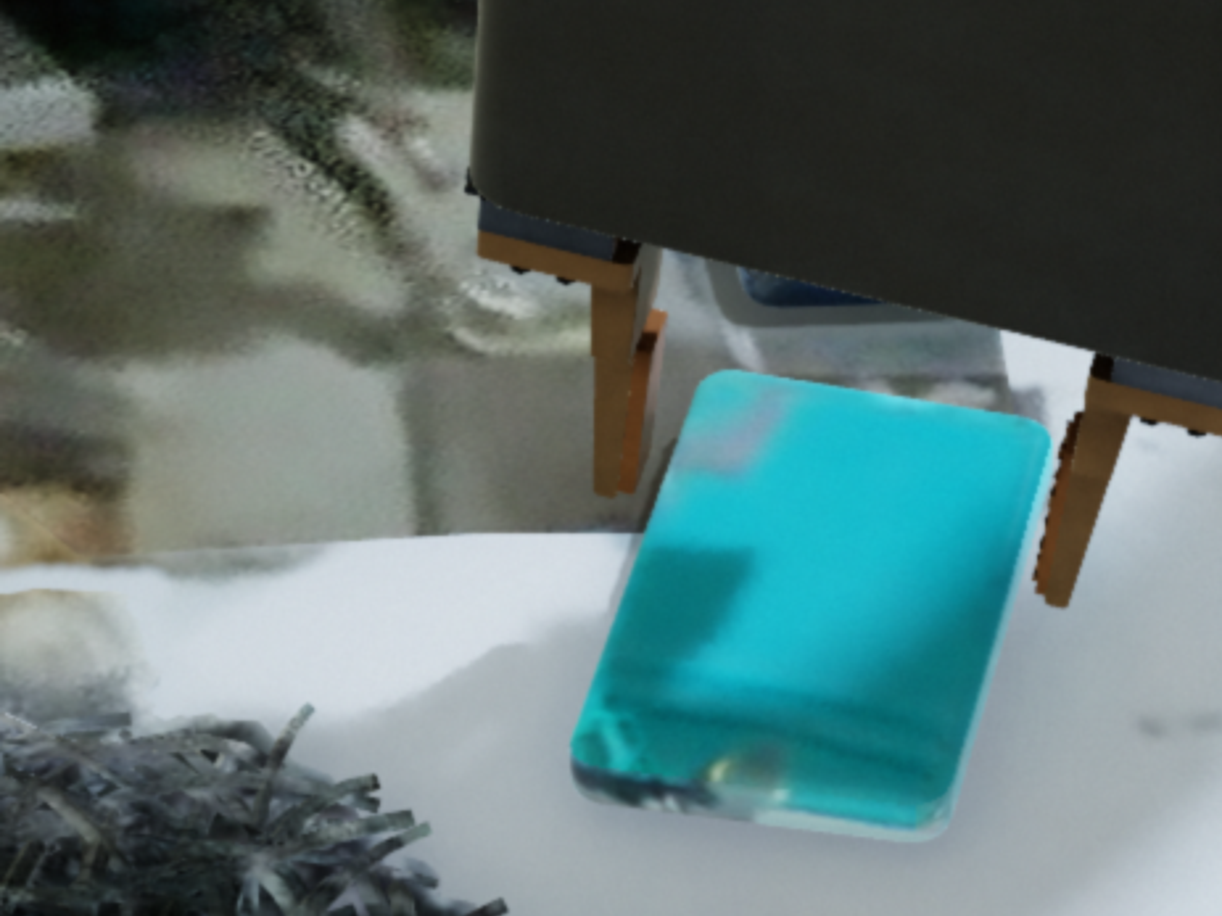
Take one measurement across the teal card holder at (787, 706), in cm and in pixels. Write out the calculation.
True size ≈ 7.0 cm
Edge pixels: (636, 559), (997, 664)
Size in pixels = √((997 - 636)² + (664 - 559)²) = 376 px
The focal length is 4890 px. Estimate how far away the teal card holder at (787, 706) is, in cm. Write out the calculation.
Distance = focal length · true size / size in pixels = 4890 · 7.0 / 376 = 91.0 cm
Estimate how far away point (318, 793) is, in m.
0.842
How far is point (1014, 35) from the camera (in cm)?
76.8
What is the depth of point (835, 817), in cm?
85.0
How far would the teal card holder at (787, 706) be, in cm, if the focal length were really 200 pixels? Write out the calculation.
Distance = focal length · true size / size in pixels = 200 · 7.0 / 376 = 3.7 cm
